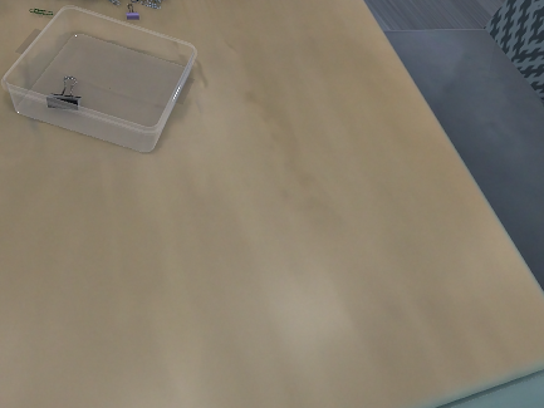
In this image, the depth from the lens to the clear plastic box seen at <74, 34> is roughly 54.5 centimeters.
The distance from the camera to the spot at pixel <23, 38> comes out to 52.3 centimeters.
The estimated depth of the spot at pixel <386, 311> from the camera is 44.6 centimeters.
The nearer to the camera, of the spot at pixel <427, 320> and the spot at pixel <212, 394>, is the spot at pixel <212, 394>.
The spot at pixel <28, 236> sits 40.0 centimeters from the camera.
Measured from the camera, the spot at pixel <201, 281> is 41.7 centimeters away.
